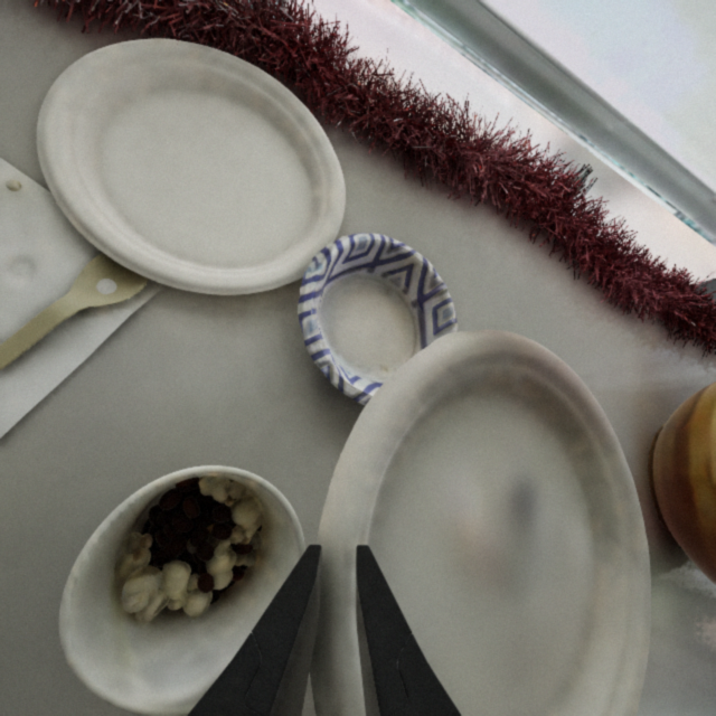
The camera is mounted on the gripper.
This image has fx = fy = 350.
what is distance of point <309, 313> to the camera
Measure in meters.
~0.266 meters
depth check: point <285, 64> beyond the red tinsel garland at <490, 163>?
no
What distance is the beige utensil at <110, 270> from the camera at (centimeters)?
~25.1 centimeters
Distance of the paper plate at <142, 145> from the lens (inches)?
~11.0 inches
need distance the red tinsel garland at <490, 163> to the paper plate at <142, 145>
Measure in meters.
~0.335 meters
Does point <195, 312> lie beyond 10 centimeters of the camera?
yes
